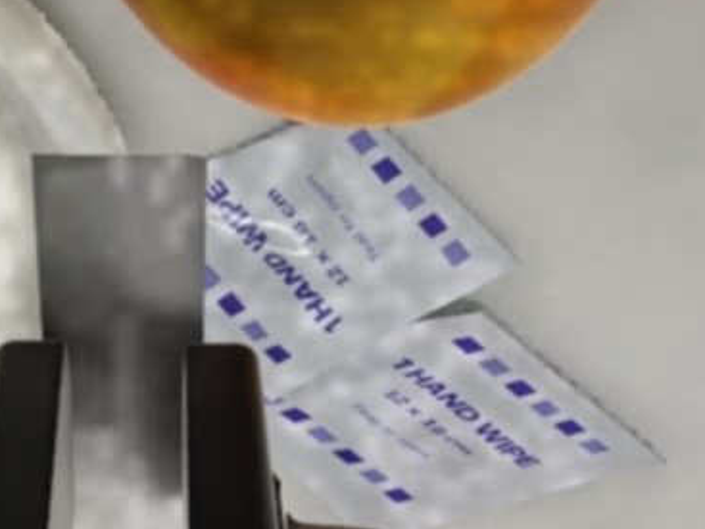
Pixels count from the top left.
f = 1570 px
How long would a straight line from the hand wipe packet near (465, 424) to the point at (611, 189) be (mm)? Answer in JSON. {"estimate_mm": 56}
What's the depth of the hand wipe packet near (465, 424) in this frame (mm)? Answer in JSON. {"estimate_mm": 302}
Looking at this photo, would you say the point at (300, 41) is nearer to the camera than the point at (25, 526)? Answer in JSON. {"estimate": false}
depth from camera for the point at (642, 256)
In mm, please. Answer in JSON. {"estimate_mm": 283}
